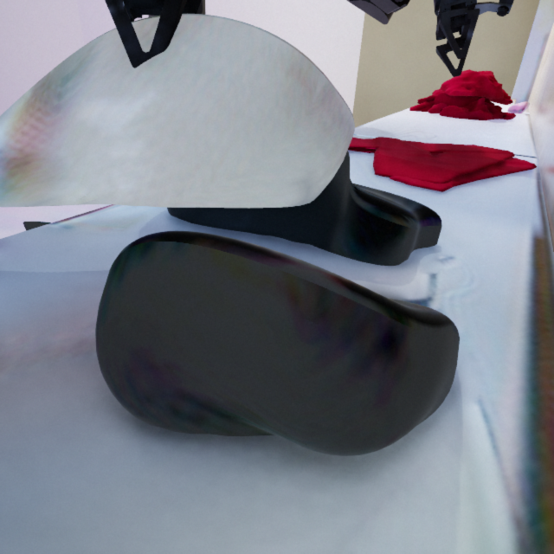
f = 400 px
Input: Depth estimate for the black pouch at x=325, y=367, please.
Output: 0.143 m
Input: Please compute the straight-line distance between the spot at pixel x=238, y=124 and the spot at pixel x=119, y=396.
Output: 0.184 m
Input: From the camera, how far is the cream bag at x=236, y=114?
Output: 0.263 m
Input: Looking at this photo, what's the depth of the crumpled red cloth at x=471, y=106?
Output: 1.280 m
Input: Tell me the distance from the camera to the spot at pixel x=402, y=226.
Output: 0.331 m
